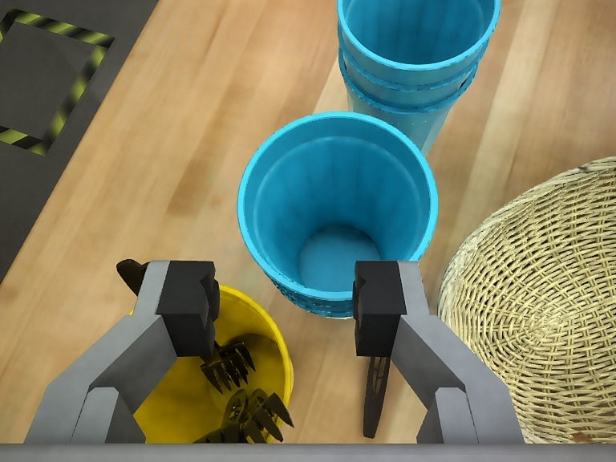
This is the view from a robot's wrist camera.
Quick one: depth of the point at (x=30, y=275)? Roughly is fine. about 36 cm
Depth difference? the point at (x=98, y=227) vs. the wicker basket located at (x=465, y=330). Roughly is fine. about 7 cm
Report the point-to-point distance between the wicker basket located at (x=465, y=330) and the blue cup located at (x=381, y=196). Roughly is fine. about 12 cm
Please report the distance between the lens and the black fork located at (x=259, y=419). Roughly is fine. about 18 cm
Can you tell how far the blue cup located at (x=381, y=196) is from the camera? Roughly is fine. about 23 cm
